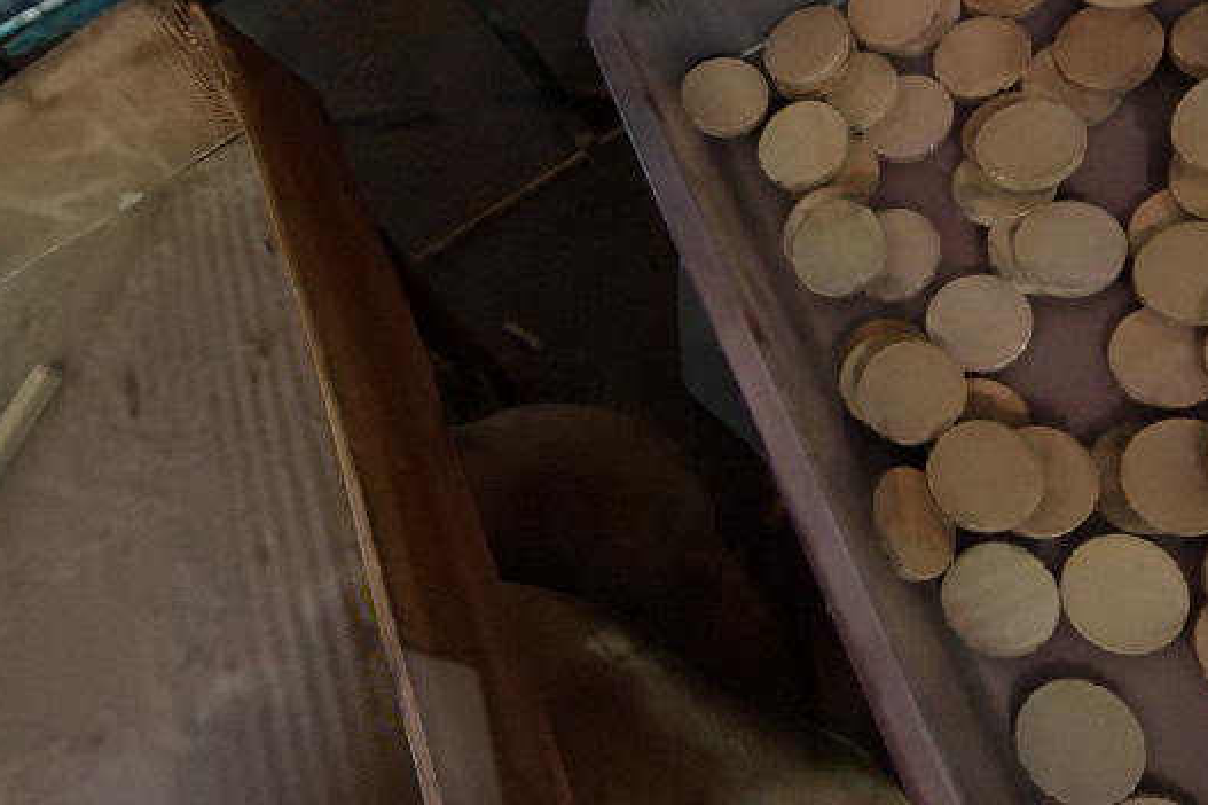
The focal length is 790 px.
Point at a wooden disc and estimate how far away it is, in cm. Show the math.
Pixel: (1112, 595)
Edge pixels: (1124, 534), (1124, 653)
Apparent span = 653 − 534 = 119 px
True span ≈ 3.4 cm
Depth = focal length × true span / apparent span = 790 × 3.4 / 119 = 22.6 cm
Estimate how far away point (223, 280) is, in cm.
28.6
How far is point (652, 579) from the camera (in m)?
0.509
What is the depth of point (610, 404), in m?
0.957
